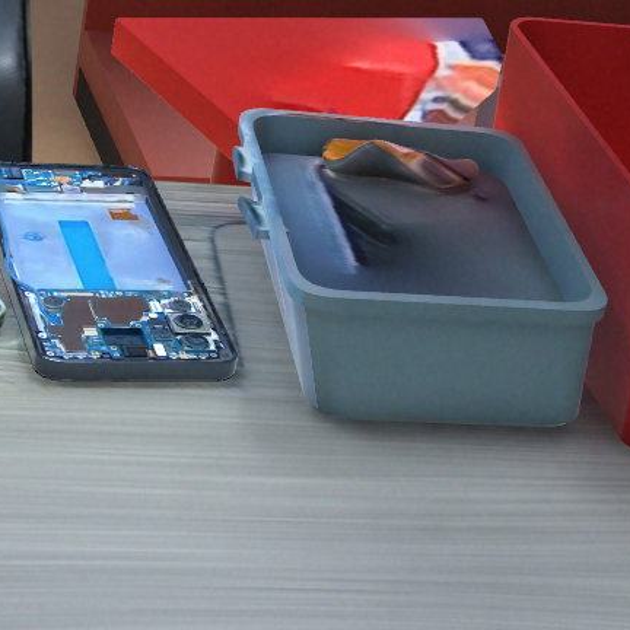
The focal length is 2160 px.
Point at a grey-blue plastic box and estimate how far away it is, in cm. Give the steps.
Position in the image: (363, 305)
Edges: (267, 261), (601, 286)
Span in pixels = √((601 − 267)² + (286 − 261)²) = 335 px
Actual span ≈ 12.1 cm
Depth = focal length × actual span / span in pixels = 2160 × 12.1 / 335 = 78.0 cm
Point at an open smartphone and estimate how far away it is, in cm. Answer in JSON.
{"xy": [149, 282], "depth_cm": 82.1}
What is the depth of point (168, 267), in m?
0.834
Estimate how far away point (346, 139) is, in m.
0.873
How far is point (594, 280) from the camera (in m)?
0.778
